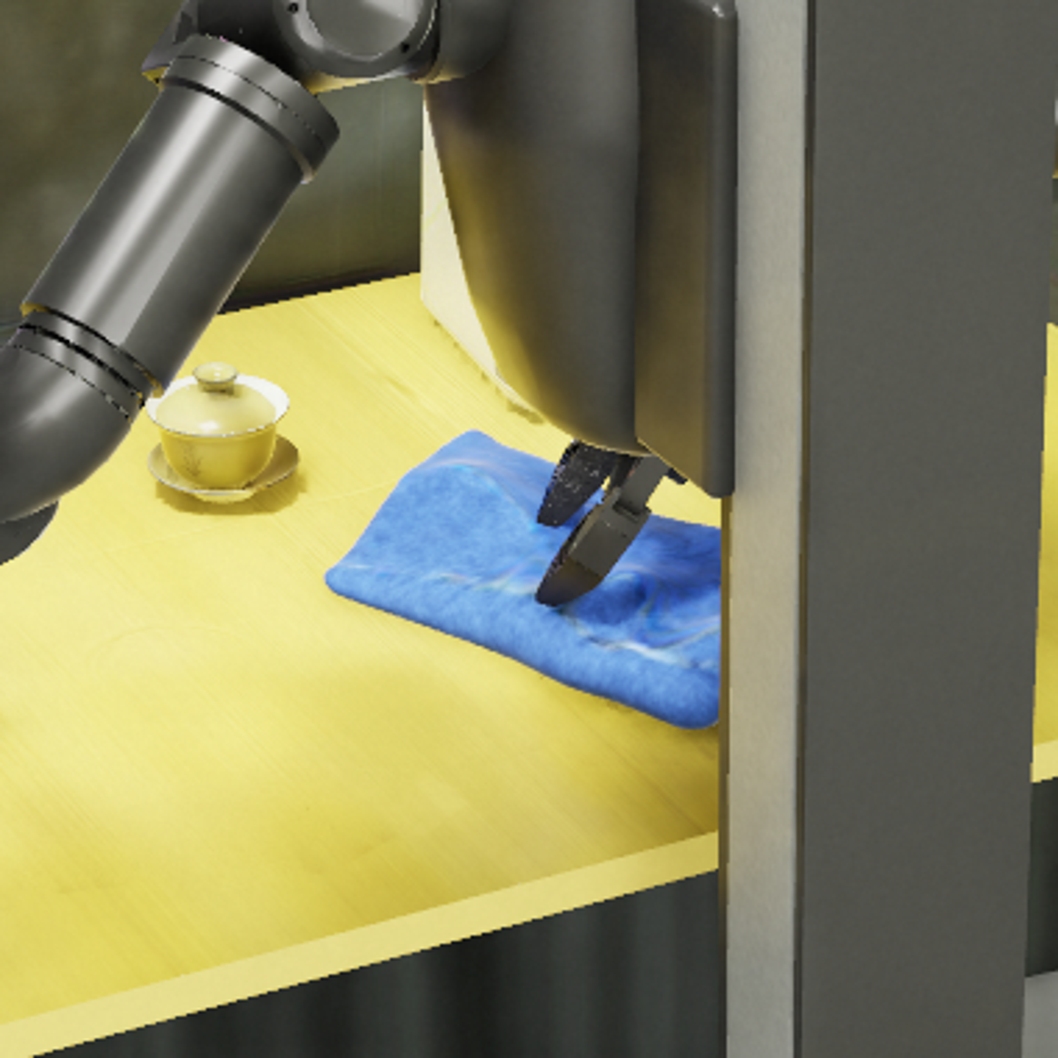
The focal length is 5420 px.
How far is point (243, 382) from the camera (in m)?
3.535
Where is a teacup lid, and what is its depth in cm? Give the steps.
Position in the image: (218, 396)
Endpoints: (167, 398), (264, 398)
Size in the image = 264 − 167 = 97 px
Physical size ≈ 6.3 cm
Depth = focal length × physical size ÷ size in the image = 5420 × 6.3 ÷ 97 = 352.0 cm
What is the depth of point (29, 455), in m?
2.692
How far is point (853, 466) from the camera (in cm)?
276.8
